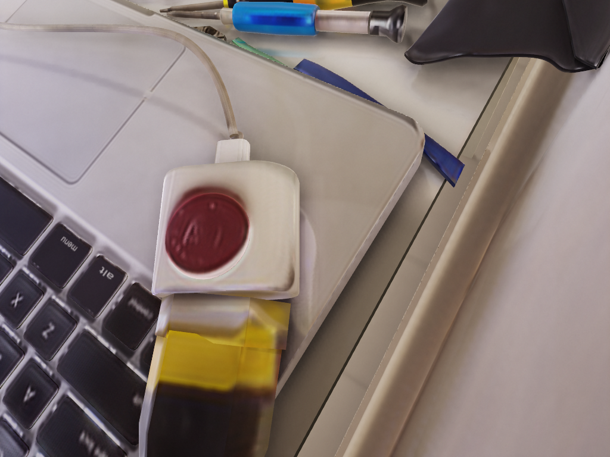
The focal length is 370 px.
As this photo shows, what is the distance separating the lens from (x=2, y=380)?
0.127 metres

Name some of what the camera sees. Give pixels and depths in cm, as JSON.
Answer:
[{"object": "white adapter", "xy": [252, 240], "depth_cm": 9.8}, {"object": "white charging cable", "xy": [226, 152], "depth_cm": 11.7}]

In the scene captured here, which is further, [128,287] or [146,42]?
[146,42]

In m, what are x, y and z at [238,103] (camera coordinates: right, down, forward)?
(-0.026, -0.049, 0.148)

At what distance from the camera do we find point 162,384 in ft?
0.310

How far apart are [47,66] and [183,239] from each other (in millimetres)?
139

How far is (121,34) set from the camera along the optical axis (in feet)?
0.568

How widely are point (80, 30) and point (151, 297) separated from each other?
4.61 inches

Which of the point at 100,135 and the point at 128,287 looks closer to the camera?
the point at 128,287

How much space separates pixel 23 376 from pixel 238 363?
86mm

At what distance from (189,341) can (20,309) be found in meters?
0.081

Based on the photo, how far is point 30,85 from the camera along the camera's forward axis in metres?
0.173

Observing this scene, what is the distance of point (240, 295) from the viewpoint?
10.7 cm

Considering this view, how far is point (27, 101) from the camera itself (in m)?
0.170

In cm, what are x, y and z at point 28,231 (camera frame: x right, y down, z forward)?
(-10.7, 0.1, 14.5)

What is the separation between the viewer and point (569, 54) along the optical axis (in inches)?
4.80

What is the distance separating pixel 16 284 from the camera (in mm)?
138

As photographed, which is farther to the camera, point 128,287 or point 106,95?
point 106,95
